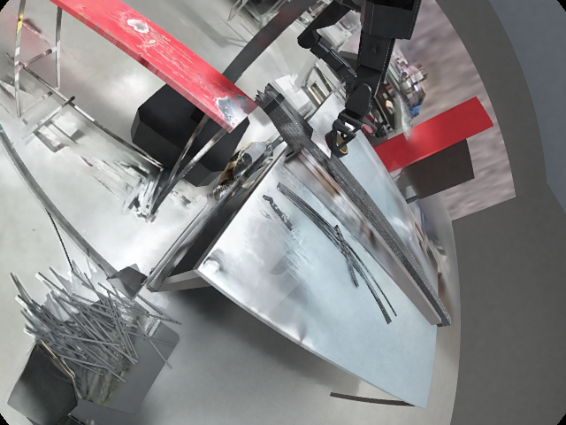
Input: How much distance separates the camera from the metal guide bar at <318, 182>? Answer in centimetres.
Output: 75.8
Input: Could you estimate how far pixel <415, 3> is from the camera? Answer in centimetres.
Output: 27.0
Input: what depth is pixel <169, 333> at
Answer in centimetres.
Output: 100.5
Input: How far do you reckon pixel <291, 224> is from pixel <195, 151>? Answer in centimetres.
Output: 79.7
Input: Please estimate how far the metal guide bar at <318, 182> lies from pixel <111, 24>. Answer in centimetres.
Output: 86.0
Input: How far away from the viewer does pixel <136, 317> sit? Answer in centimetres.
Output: 92.3
